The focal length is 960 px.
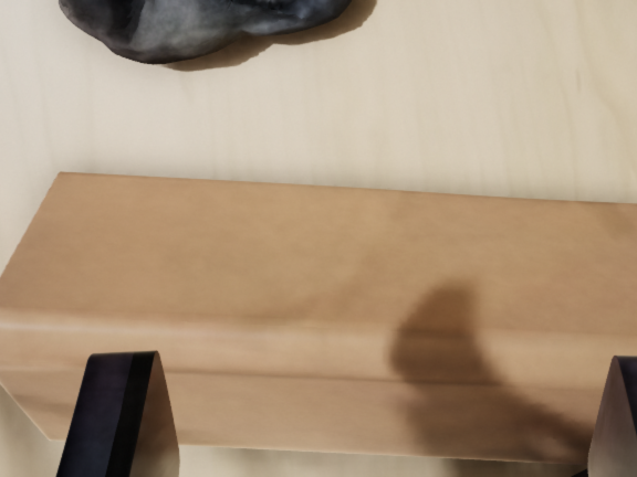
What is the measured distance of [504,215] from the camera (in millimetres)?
247

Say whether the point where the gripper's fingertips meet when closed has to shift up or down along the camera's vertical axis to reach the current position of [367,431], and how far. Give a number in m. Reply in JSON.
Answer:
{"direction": "down", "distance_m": 0.030}

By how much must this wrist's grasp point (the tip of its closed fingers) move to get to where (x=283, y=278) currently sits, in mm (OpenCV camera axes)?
(-16, -9, 103)

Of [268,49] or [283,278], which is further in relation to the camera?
[268,49]

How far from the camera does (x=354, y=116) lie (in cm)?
25.7

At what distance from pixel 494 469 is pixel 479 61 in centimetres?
11.7

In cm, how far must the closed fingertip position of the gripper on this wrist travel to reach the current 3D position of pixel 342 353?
8.9

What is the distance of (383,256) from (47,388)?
0.271ft

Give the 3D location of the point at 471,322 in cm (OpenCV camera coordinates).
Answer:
(3.3, 1.8, 20.7)

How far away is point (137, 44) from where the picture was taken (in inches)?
9.10

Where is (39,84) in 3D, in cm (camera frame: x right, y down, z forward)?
(-7.4, -4.1, 25.7)

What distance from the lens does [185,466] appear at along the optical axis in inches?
10.94

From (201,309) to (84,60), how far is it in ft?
0.284

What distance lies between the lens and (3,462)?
0.914ft

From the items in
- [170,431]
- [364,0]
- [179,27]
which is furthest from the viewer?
[364,0]

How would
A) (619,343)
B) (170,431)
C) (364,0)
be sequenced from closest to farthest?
(170,431)
(619,343)
(364,0)

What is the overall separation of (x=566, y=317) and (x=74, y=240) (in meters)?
0.115

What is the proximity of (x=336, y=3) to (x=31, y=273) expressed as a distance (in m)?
0.096

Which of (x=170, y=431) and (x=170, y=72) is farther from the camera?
(x=170, y=72)

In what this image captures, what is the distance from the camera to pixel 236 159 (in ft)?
0.852

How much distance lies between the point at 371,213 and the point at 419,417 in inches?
2.08

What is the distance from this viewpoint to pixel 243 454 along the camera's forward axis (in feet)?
0.908

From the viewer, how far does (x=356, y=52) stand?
25.3 cm

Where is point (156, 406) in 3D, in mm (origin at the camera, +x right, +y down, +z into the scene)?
(-18, 18, 105)

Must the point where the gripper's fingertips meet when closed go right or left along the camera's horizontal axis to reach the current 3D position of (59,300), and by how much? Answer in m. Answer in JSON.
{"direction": "left", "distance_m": 0.063}

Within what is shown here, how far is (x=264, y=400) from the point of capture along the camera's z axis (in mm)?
223

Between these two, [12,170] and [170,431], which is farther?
[12,170]
